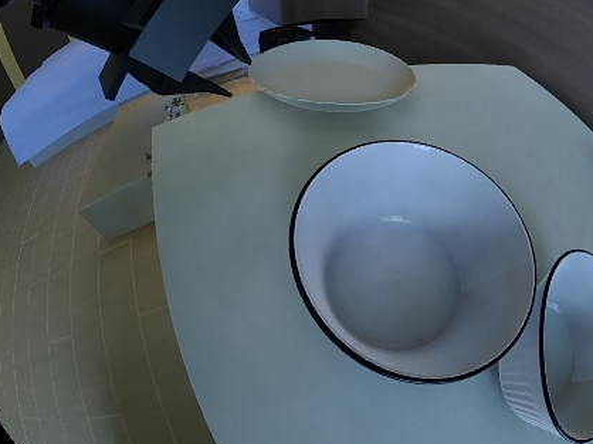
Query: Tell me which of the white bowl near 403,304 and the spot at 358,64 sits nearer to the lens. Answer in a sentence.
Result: The white bowl near 403,304 is nearer the lens.
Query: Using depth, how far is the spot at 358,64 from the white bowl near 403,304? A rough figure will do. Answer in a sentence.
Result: That's roughly 31 cm.
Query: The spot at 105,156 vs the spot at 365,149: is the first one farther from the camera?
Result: yep
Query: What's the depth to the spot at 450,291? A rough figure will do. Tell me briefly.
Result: About 13 cm.
